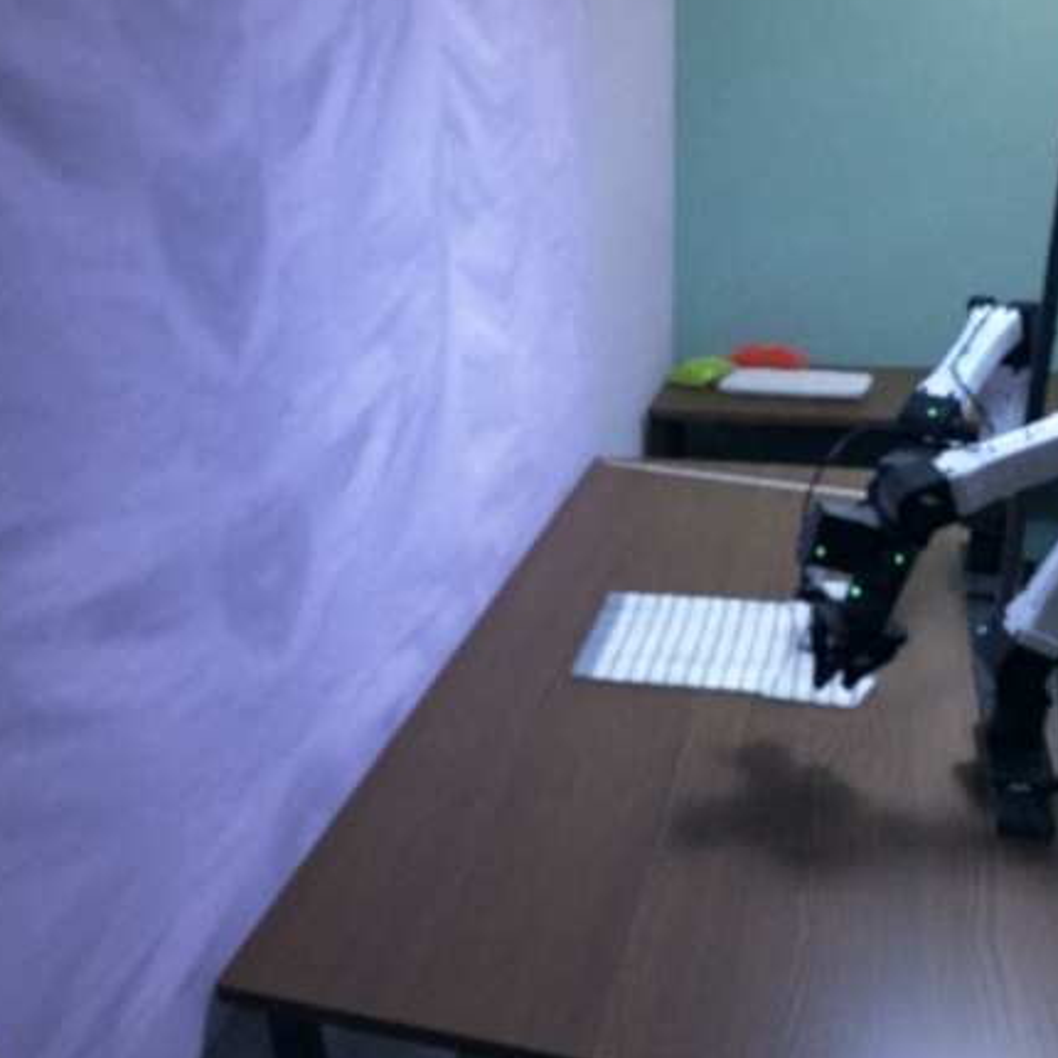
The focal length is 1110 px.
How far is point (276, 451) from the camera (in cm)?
114.3
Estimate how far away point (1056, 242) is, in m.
1.367
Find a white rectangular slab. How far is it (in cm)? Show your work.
Location: (788, 380)
Edges: (723, 381), (867, 386)
Apparent size = √((867 - 723)² + (386 - 381)²) = 144 px
Physical size ≈ 38.4 cm
Distance from the camera = focal length · physical size / apparent size = 1110 · 38.4 / 144 = 296.0 cm
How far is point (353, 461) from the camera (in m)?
1.316
